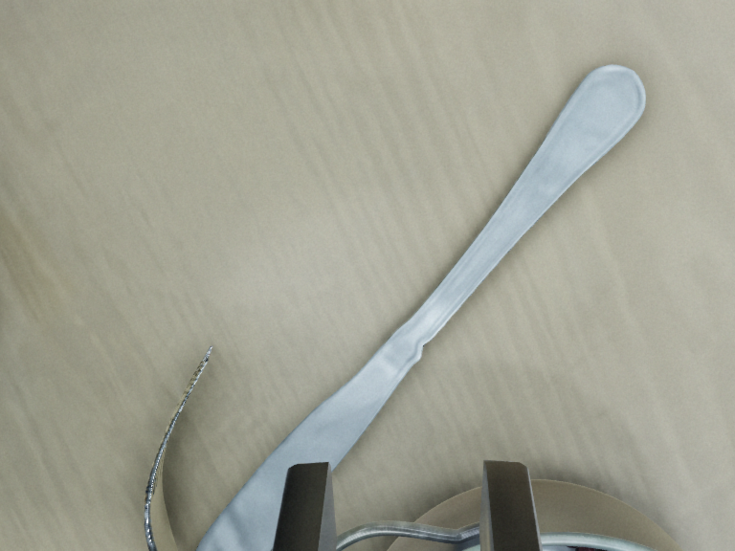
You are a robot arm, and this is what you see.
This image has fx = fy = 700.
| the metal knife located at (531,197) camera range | 8.2 in |
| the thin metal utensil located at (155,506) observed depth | 8.5 in |
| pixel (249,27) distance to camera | 8.5 in |
